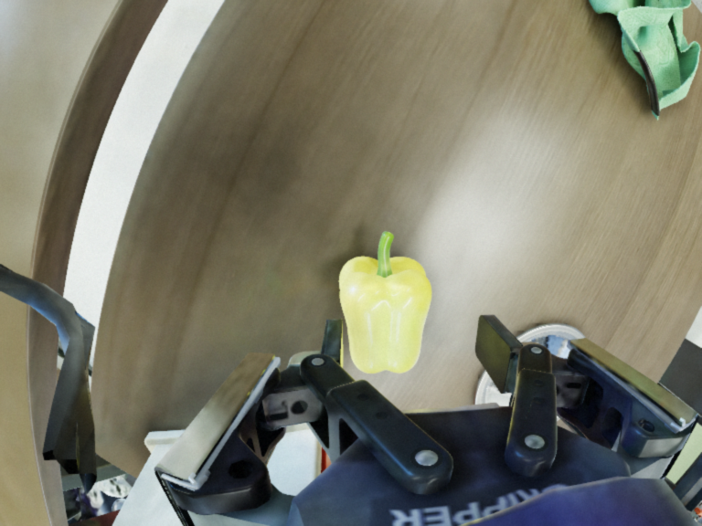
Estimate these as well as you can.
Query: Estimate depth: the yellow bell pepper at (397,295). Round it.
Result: around 15 cm
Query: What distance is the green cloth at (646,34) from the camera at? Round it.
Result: around 14 cm
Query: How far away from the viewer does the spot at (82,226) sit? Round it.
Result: around 87 cm
